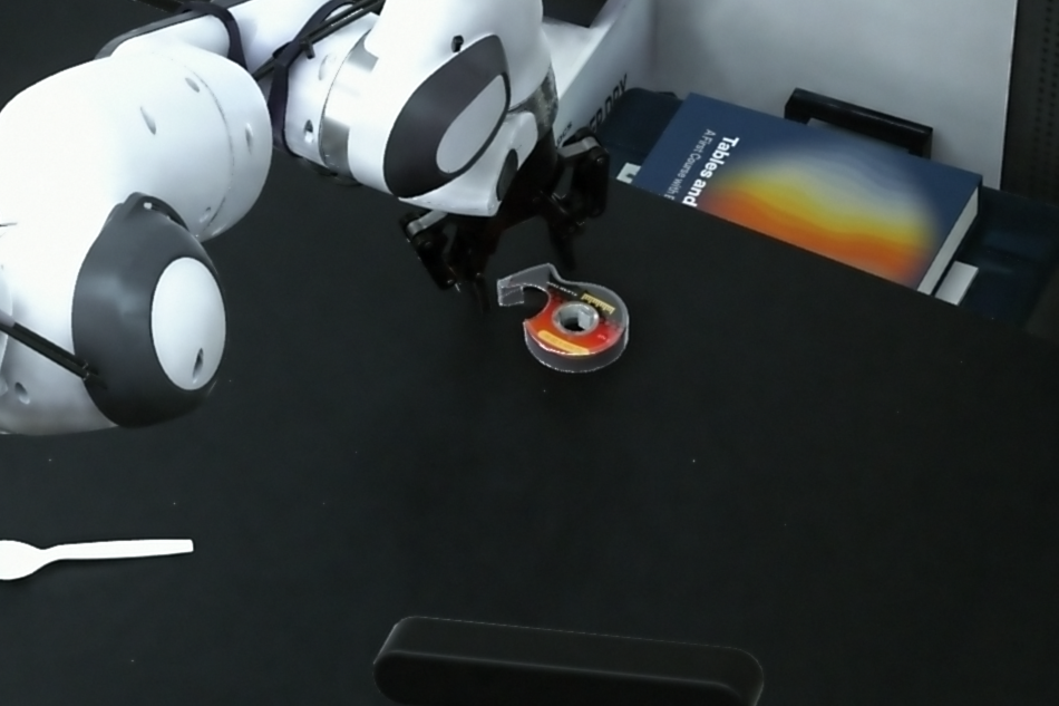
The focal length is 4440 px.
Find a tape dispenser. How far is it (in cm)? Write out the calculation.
Pixel: (610, 330)
Edges: (498, 293), (625, 347)
Size in pixels = √((625 - 498)² + (347 - 293)²) = 138 px
True size ≈ 9.4 cm
Depth = focal length · true size / size in pixels = 4440 · 9.4 / 138 = 302.4 cm
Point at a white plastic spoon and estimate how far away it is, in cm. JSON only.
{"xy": [20, 564], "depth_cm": 277.4}
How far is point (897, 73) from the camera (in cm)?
338.1
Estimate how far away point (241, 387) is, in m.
2.873
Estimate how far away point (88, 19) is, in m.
3.121
